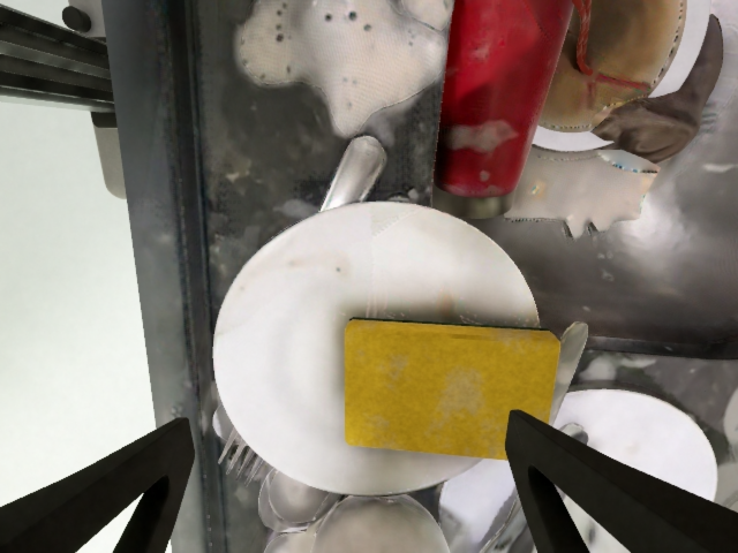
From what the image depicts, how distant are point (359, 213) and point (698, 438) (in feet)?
0.832

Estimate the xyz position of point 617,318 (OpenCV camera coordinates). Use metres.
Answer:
(0.201, 0.034, 0.317)

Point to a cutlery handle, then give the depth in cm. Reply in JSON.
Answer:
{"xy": [360, 163], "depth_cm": 20.0}

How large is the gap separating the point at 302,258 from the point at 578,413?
7.60 inches

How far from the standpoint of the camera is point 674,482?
265mm

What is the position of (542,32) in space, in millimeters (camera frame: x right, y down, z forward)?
(102, -144, 231)

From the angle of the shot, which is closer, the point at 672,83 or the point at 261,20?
the point at 261,20

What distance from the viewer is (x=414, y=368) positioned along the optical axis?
208mm

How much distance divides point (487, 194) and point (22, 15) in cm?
58.6

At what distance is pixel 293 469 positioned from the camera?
0.778ft

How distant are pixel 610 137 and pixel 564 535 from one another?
13.34 inches

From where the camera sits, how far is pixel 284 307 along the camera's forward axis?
21.6cm

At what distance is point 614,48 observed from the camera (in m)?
0.316

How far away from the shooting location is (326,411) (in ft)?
0.790

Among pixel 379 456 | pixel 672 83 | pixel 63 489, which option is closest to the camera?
pixel 63 489

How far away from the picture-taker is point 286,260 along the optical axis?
0.663 ft

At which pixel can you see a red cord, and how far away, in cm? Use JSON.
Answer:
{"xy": [582, 42], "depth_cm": 28.7}

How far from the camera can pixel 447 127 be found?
277 millimetres

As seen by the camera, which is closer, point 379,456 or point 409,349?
point 409,349
